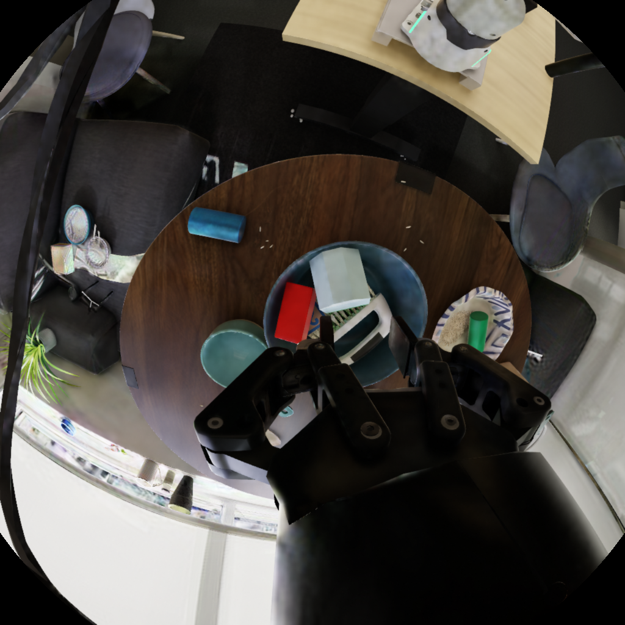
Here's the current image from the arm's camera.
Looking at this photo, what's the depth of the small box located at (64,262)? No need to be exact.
About 81 centimetres
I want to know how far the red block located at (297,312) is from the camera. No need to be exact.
About 26 centimetres
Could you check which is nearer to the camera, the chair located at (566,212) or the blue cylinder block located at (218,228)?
The blue cylinder block
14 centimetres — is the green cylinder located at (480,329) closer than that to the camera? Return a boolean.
False
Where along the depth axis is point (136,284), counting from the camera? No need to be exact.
About 31 centimetres
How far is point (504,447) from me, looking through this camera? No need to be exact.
About 6 centimetres
